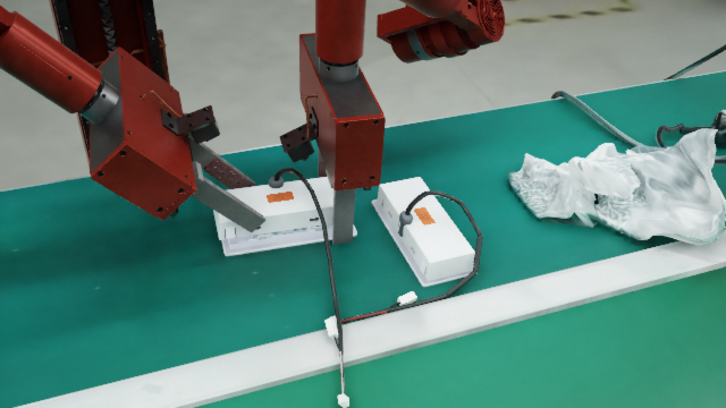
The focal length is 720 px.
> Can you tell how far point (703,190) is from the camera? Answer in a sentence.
In this image, the depth of point (703,190) is roughly 77.3 centimetres.
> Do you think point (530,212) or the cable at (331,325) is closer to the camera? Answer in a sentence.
For point (530,212) versus the cable at (331,325), closer to the camera is the cable at (331,325).
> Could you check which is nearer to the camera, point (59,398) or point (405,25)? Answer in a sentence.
For point (59,398) versus point (405,25), closer to the camera is point (59,398).
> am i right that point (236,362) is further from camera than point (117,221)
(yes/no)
no
